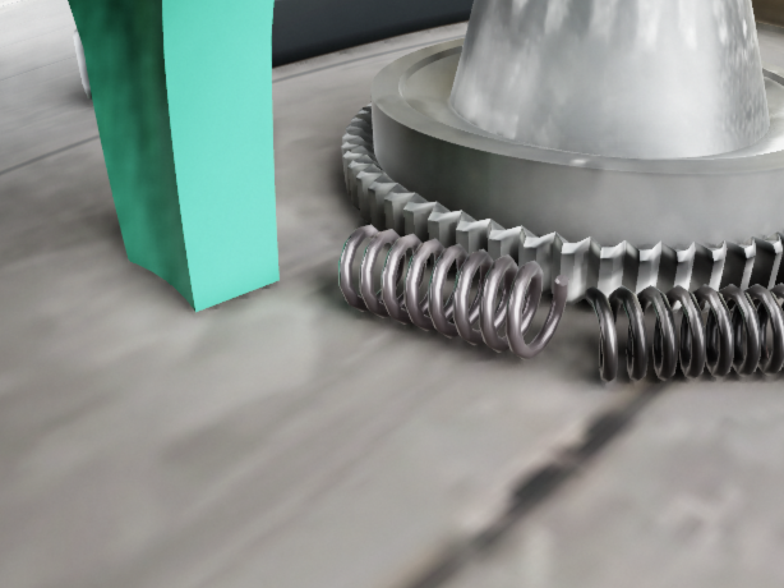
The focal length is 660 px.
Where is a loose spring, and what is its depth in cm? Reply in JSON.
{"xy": [457, 303], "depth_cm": 8.4}
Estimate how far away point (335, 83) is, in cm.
20.9
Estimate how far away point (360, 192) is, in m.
0.118
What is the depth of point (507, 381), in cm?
8.4
